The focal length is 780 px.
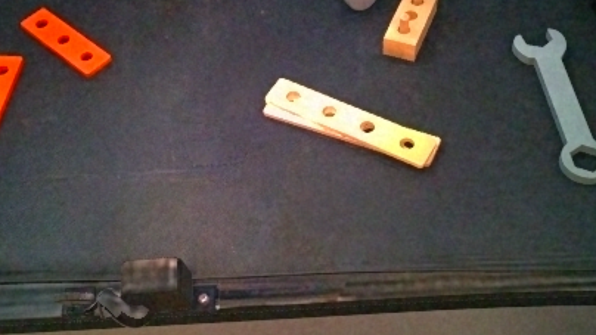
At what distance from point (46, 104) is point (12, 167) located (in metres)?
0.073

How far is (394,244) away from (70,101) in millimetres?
323

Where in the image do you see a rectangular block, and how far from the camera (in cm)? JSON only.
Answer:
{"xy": [407, 25], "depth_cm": 70.0}

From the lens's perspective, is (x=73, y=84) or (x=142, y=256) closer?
(x=142, y=256)

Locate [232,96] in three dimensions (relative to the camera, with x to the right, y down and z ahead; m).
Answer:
(-0.059, -0.064, 0.701)

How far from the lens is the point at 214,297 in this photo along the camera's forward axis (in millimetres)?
585

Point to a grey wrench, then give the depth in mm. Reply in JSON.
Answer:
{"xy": [573, 139], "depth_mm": 644}

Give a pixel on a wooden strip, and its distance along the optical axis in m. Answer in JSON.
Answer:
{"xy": [312, 104], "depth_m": 0.677}

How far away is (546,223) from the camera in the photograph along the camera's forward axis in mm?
611

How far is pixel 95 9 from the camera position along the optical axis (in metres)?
0.779

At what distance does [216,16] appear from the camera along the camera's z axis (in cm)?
76.3

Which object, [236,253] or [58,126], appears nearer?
[236,253]

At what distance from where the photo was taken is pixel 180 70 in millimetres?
724

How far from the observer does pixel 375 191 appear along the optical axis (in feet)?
2.083

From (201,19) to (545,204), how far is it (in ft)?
1.188

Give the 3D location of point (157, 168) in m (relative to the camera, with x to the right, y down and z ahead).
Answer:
(-0.119, 0.001, 0.657)

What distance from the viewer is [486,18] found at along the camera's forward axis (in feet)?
2.439

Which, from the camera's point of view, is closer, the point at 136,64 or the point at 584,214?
the point at 584,214

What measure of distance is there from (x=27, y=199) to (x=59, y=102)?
0.353 feet

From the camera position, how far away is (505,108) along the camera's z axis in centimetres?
67.9
